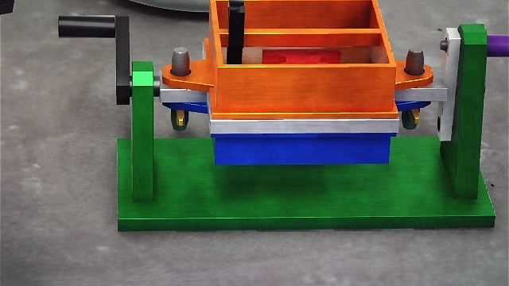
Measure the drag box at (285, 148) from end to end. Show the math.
Physical span ≈ 11.5 cm
Edges: (213, 149), (389, 148)
Apparent span = √((389 - 213)² + (149 - 148)²) = 176 px
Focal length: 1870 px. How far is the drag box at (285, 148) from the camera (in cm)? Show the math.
Distance = focal length · physical span / apparent span = 1870 · 11.5 / 176 = 122.2 cm
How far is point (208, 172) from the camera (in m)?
1.284
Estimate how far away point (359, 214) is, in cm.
124.4
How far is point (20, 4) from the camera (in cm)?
151.9
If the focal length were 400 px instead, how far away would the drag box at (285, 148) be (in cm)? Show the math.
Distance = focal length · physical span / apparent span = 400 · 11.5 / 176 = 26.1 cm
